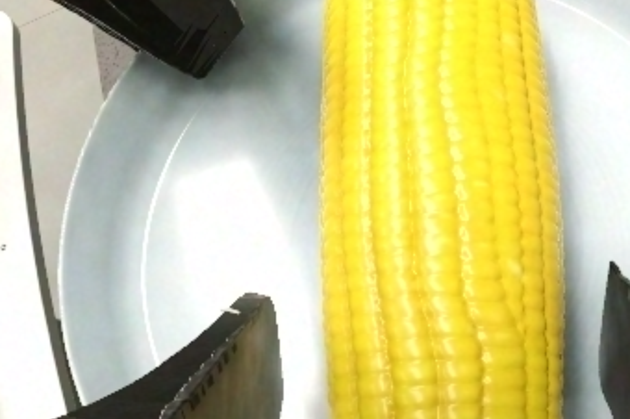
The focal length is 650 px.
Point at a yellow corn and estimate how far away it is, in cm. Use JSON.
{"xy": [425, 71], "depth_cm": 10.9}
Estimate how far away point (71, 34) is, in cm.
138.0
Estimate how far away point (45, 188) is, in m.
1.216
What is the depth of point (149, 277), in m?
0.144
